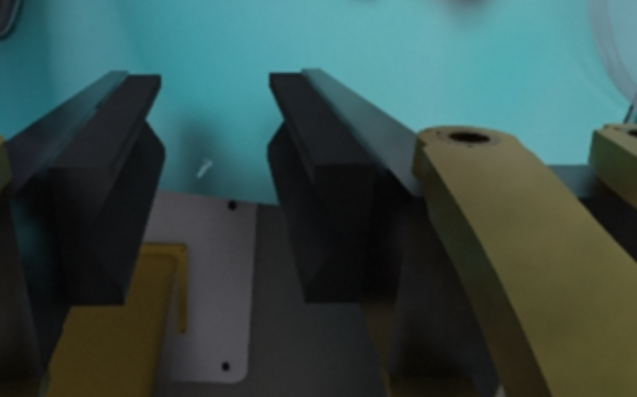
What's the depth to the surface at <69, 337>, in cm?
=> 69.3
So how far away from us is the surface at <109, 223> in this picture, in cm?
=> 7.7
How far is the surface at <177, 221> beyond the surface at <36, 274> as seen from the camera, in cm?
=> 91.3
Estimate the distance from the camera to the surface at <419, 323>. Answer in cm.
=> 6.2
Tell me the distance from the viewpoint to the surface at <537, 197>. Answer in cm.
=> 4.5
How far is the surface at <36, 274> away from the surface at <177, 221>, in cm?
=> 94.2
